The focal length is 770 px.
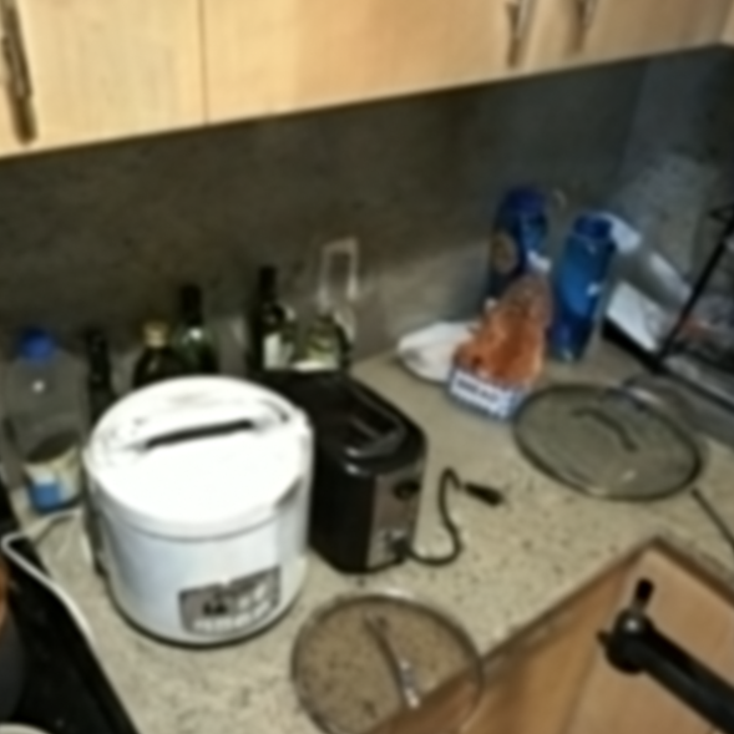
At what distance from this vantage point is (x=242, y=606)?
87.1 cm

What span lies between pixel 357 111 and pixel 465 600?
0.750 m

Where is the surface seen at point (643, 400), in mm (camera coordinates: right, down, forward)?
(514, 64, 1458)

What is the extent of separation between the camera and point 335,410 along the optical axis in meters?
1.031

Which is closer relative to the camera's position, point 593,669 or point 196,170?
point 196,170

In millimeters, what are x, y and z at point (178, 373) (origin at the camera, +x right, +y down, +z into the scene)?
(-269, 9, 1081)

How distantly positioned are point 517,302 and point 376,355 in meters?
0.287

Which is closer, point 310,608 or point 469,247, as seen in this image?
point 310,608

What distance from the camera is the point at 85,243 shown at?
102.2 cm

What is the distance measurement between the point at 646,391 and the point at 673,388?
6.1 centimetres

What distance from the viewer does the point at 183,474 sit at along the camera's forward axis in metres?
0.823

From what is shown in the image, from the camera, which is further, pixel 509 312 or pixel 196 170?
pixel 509 312

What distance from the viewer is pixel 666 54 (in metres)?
1.608

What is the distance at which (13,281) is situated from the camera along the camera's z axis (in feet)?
3.217

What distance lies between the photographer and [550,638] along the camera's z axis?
1.220 metres

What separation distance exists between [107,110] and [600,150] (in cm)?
126.1

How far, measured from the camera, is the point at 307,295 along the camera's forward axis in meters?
1.328
